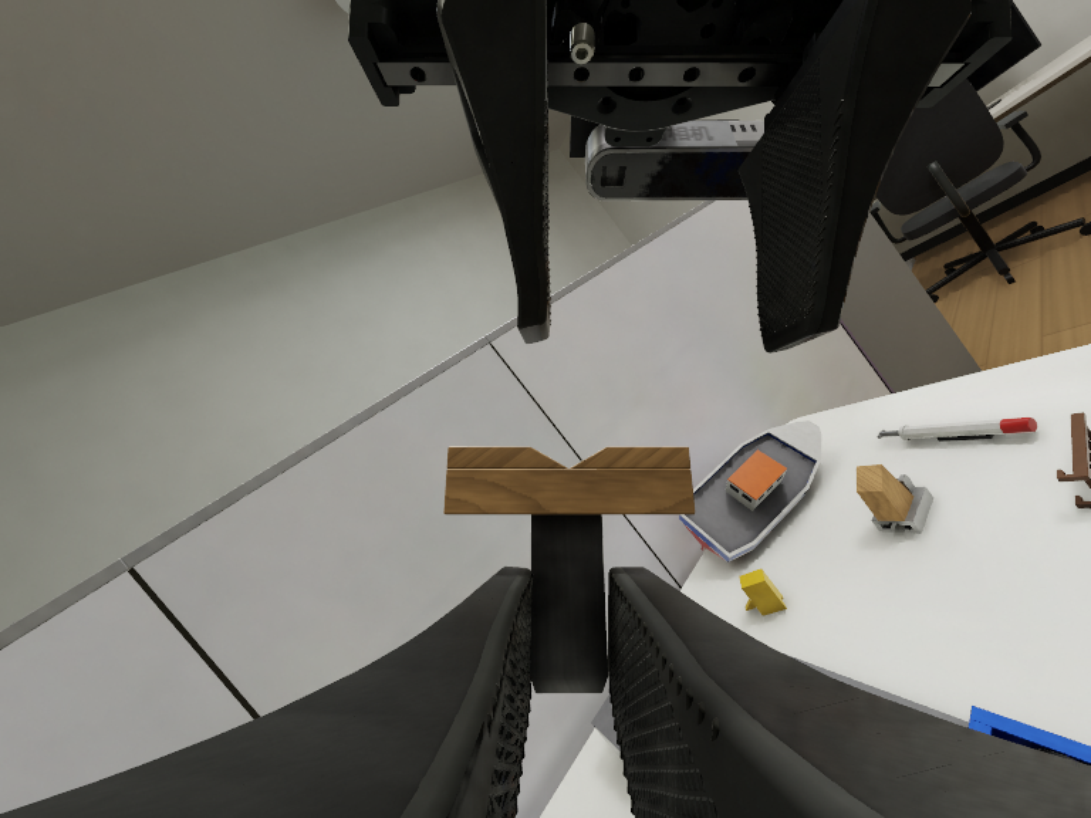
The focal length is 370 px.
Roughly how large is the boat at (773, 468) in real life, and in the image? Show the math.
True span ≈ 23.4 cm
Edge pixels: (699, 543), (816, 426)
Span in pixels = √((816 - 699)² + (543 - 426)²) = 165 px
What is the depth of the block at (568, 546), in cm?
6.6
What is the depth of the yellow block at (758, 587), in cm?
36.2
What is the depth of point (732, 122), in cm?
17.1
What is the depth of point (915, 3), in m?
0.075
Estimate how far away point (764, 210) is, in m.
0.111
